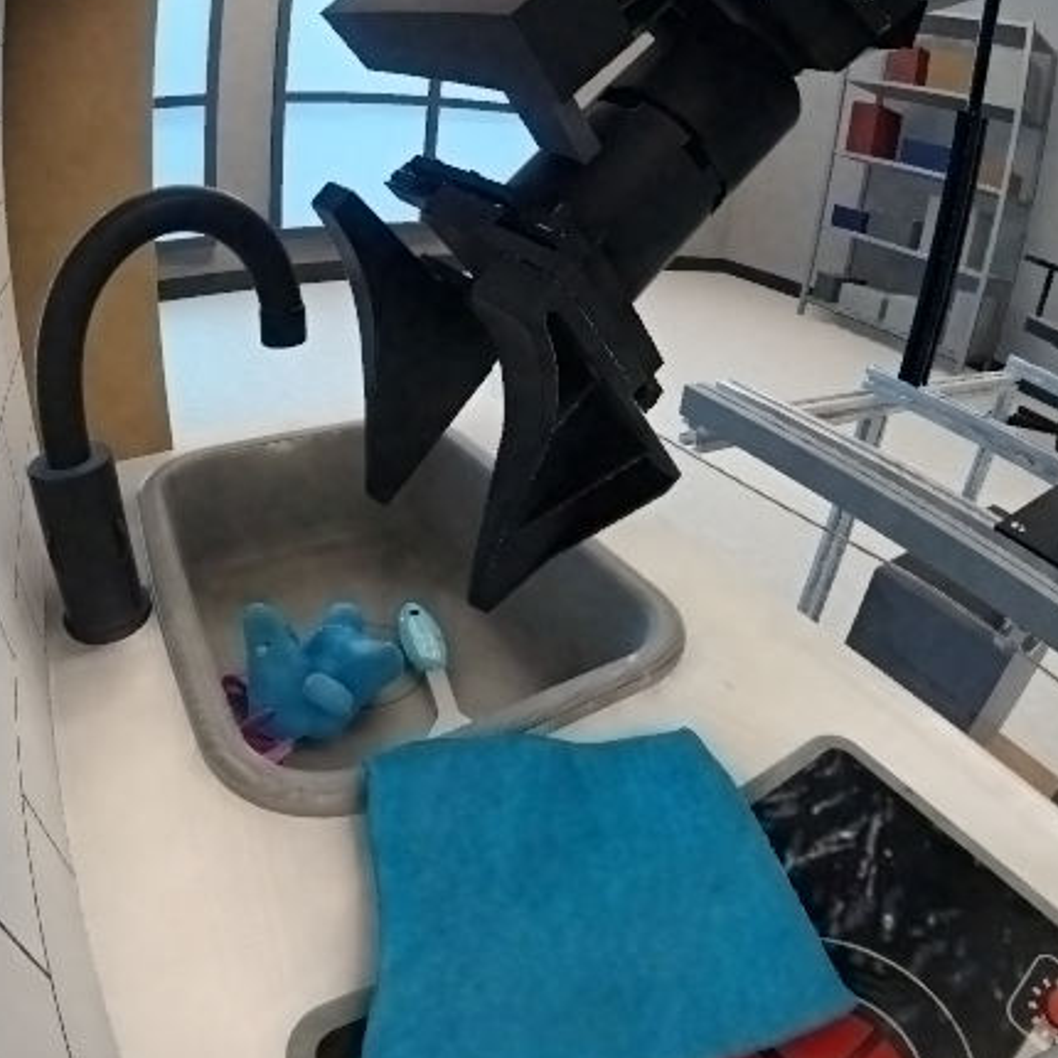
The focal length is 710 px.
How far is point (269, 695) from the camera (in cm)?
26.4
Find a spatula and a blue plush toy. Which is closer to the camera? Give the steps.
Spatula: pixel (431, 653), depth ≈ 32.7 cm
Blue plush toy: pixel (345, 668), depth ≈ 27.9 cm
Comparison: 27.9 < 32.7
Closer to the camera: blue plush toy
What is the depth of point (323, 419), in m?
0.406
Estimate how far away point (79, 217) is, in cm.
26.8
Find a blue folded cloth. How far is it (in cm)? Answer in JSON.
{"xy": [557, 877], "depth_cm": 15.9}
